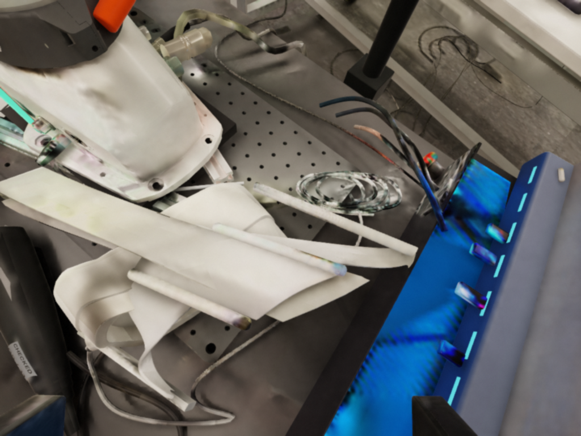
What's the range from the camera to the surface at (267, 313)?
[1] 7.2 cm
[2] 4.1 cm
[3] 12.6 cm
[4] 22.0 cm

4

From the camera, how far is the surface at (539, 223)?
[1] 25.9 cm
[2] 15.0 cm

1

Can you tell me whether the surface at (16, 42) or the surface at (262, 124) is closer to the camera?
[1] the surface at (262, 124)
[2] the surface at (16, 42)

2

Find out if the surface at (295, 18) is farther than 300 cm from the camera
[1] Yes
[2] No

2

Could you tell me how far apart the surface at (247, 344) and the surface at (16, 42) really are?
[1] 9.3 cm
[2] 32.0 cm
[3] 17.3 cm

2

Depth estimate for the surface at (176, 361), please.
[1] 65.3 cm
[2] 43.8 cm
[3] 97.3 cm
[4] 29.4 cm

4

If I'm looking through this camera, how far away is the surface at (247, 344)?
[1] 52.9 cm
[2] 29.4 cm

2

